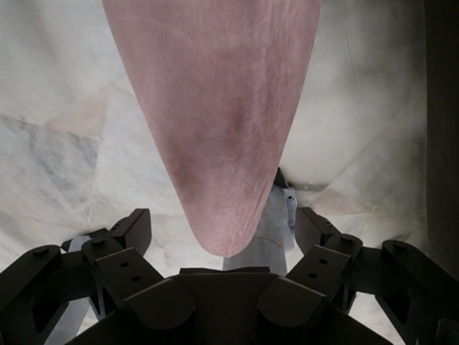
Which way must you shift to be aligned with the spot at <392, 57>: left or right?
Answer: right
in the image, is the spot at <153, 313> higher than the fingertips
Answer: no
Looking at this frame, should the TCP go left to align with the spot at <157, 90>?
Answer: yes
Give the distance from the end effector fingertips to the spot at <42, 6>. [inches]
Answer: 17.5 in
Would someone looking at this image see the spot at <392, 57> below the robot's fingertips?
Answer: no
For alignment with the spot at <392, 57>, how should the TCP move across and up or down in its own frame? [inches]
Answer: 10.1 in right; 5.8 in up
